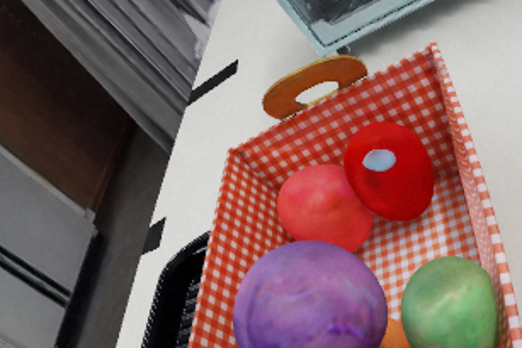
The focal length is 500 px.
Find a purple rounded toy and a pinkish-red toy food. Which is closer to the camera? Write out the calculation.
Purple rounded toy: at (306, 336), depth ≈ 20.8 cm
Pinkish-red toy food: at (315, 214), depth ≈ 32.5 cm
Comparison: 20.8 < 32.5
Answer: purple rounded toy
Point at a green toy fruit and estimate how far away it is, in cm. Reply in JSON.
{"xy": [459, 323], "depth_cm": 18.0}
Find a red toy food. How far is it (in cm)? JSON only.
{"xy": [402, 170], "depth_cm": 29.8}
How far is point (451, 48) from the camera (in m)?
0.435
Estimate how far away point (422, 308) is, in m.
0.189
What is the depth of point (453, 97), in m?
0.248
